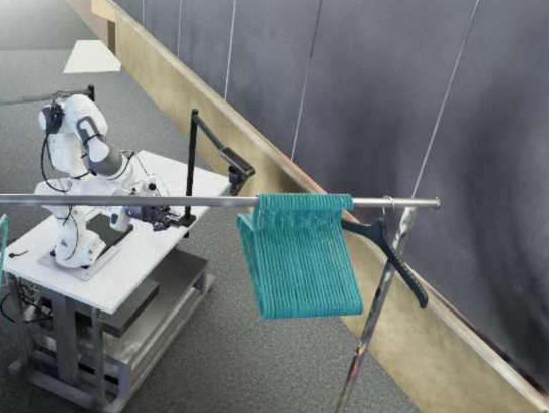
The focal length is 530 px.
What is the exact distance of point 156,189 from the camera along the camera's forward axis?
1669 millimetres

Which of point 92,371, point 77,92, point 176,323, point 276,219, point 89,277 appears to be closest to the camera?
point 276,219

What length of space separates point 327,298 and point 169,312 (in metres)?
1.605

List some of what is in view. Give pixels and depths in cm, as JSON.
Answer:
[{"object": "green hanger", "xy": [251, 274], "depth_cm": 139.3}, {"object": "metal clothes rail", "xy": [121, 201], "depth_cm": 122.1}, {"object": "black hanger", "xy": [371, 232], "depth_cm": 147.4}]

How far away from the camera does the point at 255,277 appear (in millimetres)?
1385

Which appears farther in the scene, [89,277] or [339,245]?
[89,277]

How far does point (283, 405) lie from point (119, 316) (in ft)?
3.109

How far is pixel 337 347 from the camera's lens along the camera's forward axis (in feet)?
10.189

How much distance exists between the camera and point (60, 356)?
244.3cm

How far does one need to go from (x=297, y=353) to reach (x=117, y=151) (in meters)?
1.862

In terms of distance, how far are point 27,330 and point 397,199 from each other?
2.001 metres

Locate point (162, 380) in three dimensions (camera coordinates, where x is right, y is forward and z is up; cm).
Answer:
(-58.2, 272.9, -89.8)

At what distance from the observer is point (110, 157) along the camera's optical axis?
155.2 cm

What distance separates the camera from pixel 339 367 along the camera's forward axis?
298.0 cm

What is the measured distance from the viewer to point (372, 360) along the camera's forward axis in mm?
3061

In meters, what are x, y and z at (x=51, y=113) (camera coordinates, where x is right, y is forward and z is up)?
(-0.769, 1.799, 0.322)

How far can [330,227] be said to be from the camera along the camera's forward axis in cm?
142.3

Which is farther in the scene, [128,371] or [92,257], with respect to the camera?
[128,371]
